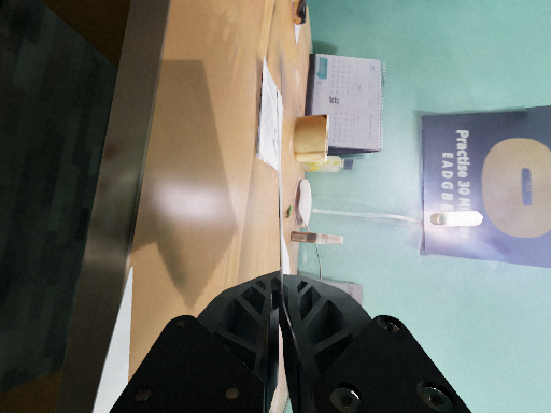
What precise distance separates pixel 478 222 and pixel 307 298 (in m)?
0.624

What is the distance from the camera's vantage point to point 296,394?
0.196ft

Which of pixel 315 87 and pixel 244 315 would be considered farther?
pixel 315 87

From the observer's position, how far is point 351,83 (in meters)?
0.639

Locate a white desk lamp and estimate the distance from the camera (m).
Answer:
(462, 217), 0.559 m

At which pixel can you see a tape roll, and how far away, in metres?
(306, 146), 0.505 metres

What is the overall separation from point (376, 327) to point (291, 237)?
48.0cm

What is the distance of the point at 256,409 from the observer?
4.0cm

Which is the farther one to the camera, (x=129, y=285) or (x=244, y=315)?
(x=129, y=285)

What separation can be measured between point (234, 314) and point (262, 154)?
236 mm

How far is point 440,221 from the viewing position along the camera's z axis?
57.4 centimetres

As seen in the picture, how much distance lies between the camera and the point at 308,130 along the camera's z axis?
499 mm

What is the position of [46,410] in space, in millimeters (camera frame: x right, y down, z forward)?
(-505, 450, 558)

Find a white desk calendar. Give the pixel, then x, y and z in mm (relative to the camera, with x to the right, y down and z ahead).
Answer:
(326,88), at (129, -297, 636)

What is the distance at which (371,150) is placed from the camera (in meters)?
0.612

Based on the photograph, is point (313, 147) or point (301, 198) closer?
point (313, 147)

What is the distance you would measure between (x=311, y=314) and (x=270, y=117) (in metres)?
0.294

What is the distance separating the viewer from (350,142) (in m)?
0.615

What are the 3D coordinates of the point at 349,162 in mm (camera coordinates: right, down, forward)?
(185, -109, 634)

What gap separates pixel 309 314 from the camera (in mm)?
76

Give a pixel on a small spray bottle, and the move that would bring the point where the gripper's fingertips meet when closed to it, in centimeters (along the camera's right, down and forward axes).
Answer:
[314,238], offset (8.0, 2.6, 40.3)
